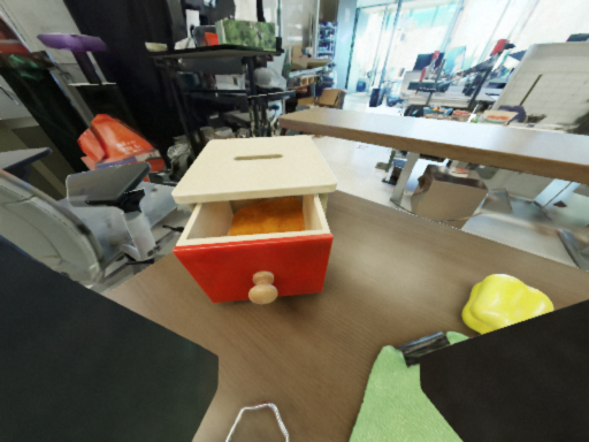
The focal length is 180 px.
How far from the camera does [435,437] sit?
4.71 inches

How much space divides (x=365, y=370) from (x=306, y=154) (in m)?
0.219

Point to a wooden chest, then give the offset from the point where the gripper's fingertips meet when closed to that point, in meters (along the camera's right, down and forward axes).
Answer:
(226, 161), offset (-0.086, -0.122, 0.136)

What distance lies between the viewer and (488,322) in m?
0.152

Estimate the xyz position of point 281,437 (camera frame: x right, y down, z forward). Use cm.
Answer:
(-0.9, 14.9, 12.1)

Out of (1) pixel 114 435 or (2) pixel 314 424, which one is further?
(2) pixel 314 424

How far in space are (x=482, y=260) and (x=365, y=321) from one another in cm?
19.1

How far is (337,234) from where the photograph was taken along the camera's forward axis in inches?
10.63

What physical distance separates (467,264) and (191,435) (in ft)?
1.014

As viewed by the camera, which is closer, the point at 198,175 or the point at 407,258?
the point at 198,175

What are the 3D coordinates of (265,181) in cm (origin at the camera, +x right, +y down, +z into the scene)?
(-2.8, -3.7, 16.6)

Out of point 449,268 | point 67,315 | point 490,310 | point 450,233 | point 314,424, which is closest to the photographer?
point 67,315

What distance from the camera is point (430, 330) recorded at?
171 millimetres

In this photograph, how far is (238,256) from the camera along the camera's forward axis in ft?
0.438

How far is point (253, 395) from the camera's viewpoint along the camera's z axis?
0.137m

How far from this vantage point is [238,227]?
0.209 meters

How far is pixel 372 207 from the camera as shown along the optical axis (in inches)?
12.63

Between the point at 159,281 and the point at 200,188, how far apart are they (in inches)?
5.42
